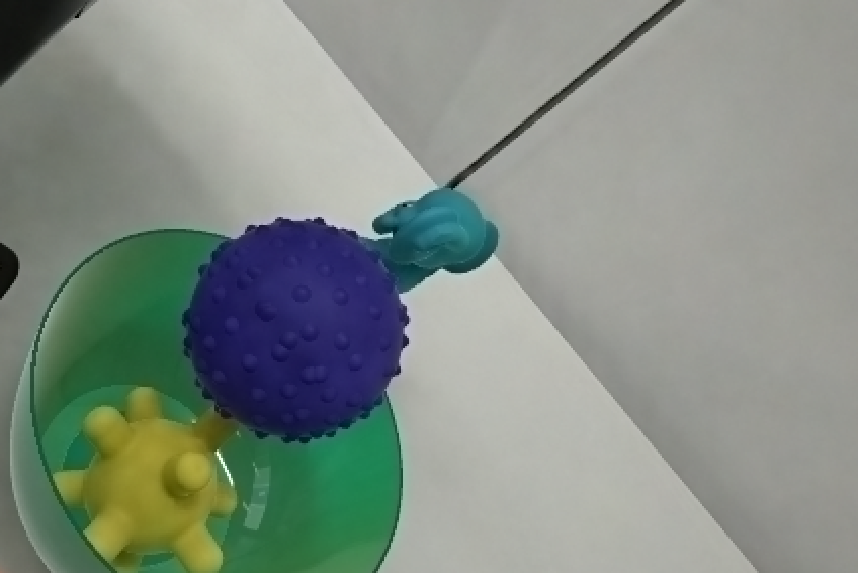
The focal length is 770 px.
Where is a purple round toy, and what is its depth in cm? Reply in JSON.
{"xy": [282, 308], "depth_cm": 25.3}
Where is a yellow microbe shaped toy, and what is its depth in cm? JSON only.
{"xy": [130, 517], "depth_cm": 26.3}
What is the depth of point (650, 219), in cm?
58.0
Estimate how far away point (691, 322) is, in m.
0.596
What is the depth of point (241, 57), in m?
0.553
